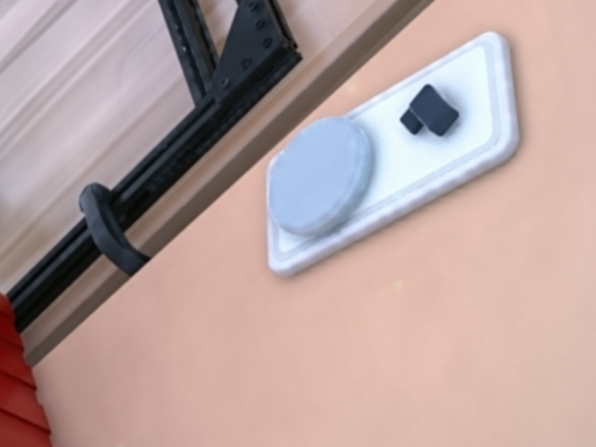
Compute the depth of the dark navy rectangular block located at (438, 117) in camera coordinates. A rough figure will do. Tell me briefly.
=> Looks like 1.1 m.
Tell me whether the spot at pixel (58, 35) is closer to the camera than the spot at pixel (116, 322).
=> No
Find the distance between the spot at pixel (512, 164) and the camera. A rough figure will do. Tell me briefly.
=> I'd estimate 1.1 m.
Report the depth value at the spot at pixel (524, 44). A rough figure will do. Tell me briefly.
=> It's roughly 1.1 m from the lens.
